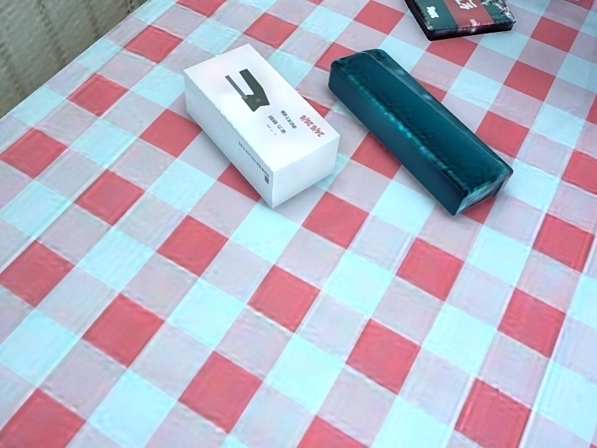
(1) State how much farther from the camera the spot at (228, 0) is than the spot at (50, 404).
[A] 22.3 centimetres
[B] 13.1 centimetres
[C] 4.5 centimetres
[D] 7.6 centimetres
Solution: [A] 22.3 centimetres
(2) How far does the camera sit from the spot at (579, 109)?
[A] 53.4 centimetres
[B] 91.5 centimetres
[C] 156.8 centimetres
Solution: [A] 53.4 centimetres
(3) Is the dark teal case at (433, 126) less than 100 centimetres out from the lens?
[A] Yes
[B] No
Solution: [A] Yes
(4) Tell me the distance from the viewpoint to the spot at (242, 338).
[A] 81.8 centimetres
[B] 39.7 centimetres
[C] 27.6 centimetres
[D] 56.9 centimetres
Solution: [B] 39.7 centimetres
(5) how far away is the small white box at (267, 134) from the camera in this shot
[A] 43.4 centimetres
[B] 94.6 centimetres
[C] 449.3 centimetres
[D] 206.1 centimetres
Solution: [A] 43.4 centimetres
